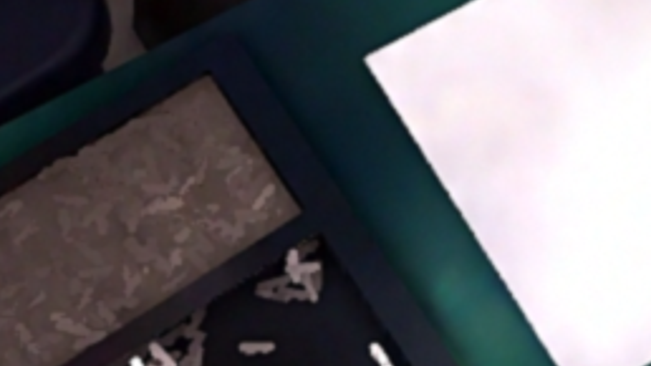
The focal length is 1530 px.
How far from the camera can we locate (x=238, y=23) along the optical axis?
76.7 centimetres

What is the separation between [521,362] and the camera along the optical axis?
0.74m

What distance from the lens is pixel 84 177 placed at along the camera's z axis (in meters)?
0.73

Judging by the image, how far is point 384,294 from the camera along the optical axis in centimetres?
73.0

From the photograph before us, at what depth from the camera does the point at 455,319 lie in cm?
74.5

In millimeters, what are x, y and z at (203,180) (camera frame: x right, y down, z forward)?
(-58, -1, 735)

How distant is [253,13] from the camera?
769 mm

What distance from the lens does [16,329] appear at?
0.71 m

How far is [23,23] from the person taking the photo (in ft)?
3.49

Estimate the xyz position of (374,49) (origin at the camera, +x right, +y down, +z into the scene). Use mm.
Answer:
(25, -67, 774)

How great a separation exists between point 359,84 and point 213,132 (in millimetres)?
79

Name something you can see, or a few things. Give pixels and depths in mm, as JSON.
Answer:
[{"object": "white sheet", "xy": [644, 213], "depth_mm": 769}]
